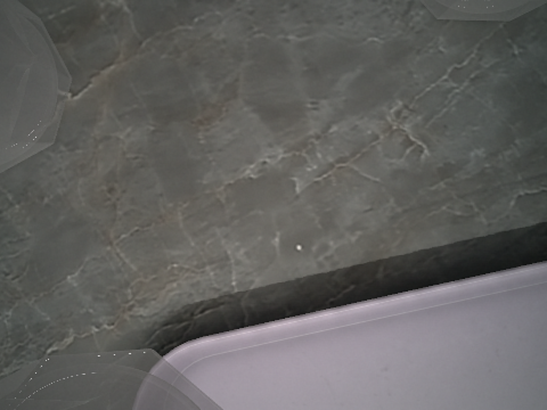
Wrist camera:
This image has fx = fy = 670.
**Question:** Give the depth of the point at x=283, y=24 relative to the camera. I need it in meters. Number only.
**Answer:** 0.250

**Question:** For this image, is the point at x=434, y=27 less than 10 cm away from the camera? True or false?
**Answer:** false

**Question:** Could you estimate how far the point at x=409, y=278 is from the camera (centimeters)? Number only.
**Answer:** 25.4

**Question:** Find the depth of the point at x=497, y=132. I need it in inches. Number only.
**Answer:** 9.9

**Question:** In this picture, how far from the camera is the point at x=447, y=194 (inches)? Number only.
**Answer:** 9.9

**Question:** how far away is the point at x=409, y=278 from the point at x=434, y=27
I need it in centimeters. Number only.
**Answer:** 9.3

